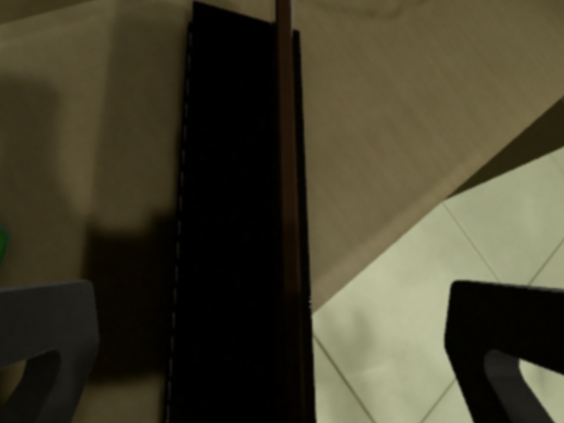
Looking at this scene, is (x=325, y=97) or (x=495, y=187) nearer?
(x=325, y=97)

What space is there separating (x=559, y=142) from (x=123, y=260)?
90.4cm

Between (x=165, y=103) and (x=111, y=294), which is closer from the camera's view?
(x=111, y=294)

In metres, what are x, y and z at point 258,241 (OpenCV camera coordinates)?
(-0.013, 0.016, 0.225)

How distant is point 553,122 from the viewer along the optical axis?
0.843 m

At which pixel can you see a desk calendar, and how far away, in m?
[258, 137], 0.245 m

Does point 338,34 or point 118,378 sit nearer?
point 118,378

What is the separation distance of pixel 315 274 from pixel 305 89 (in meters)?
0.131

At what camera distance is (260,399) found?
0.201 meters

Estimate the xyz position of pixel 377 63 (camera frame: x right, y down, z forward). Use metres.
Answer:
(0.075, -0.116, 0.340)

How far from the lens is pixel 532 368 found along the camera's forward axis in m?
1.237

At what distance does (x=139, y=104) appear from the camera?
24.6 cm

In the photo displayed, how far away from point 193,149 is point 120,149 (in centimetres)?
4.3

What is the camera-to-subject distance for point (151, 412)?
0.200 meters

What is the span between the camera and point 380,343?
106.1 cm

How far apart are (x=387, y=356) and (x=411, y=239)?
32.9 cm

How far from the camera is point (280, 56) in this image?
0.129m

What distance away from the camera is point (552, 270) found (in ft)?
4.602
